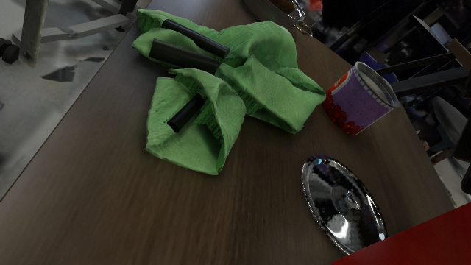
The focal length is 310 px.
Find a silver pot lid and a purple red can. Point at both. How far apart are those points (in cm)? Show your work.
Silver pot lid: pixel (333, 210), depth ≈ 24.2 cm
Purple red can: pixel (341, 100), depth ≈ 33.4 cm
Offset in the image plane ≈ 10.4 cm
Depth offset = 33.4 - 24.2 = 9.2 cm
Total distance = √(offset in the image plane² + depth offset²) = √(10.4² + 9.2²) = 13.9 cm
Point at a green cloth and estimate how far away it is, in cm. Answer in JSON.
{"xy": [266, 73], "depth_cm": 24.9}
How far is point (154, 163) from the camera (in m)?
0.174
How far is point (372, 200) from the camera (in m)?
0.285
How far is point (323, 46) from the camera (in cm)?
50.0
